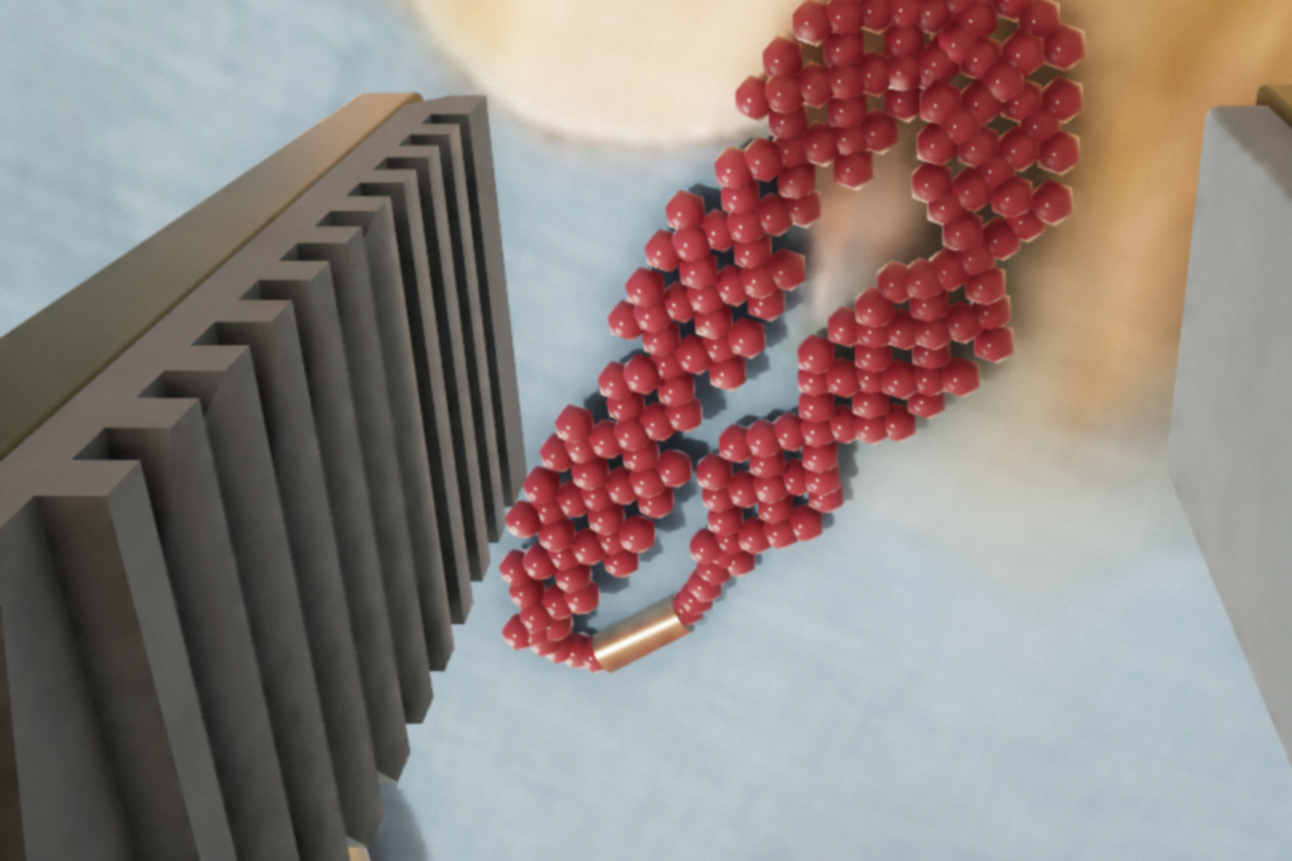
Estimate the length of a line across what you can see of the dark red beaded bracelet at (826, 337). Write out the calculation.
Actual size ~ 2.9 cm
Edge pixels: (654, 233), (944, 409)
Apparent size = sqrt((944 - 654)**2 + (409 - 233)**2) = 339 px
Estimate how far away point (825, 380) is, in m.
0.119
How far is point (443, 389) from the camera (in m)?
0.069
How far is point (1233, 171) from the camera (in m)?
0.070
